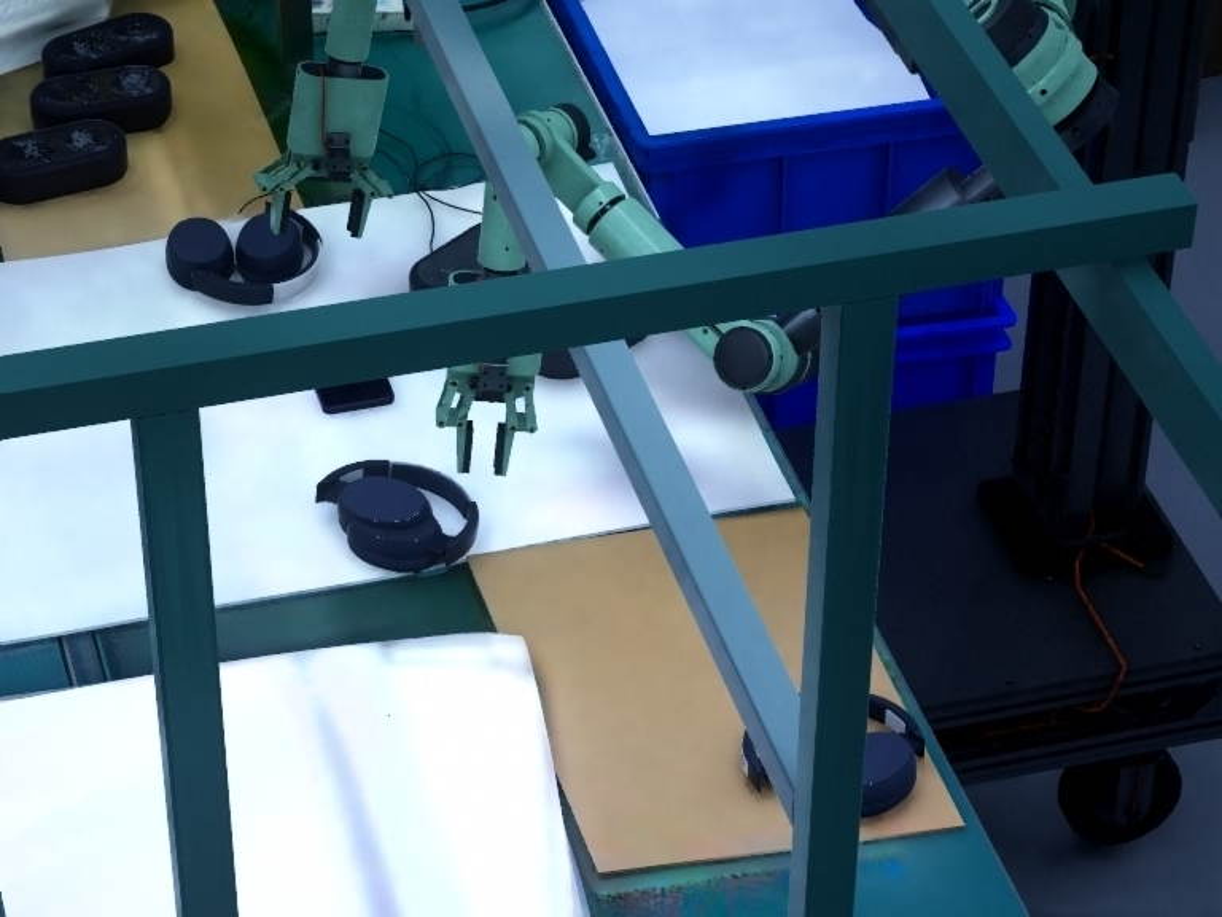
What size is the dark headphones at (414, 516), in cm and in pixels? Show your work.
Physical span ≈ 14.2 cm
Edges: (339, 516), (478, 516)
Span in the image = 478 − 339 = 139 px
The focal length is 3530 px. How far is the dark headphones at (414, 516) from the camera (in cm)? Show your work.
Depth = focal length × physical span / span in the image = 3530 × 14.2 / 139 = 360.6 cm
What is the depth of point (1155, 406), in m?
2.270
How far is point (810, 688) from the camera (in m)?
2.486
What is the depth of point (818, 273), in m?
2.241
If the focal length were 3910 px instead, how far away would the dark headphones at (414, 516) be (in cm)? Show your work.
Depth = focal length × physical span / span in the image = 3910 × 14.2 / 139 = 399.4 cm
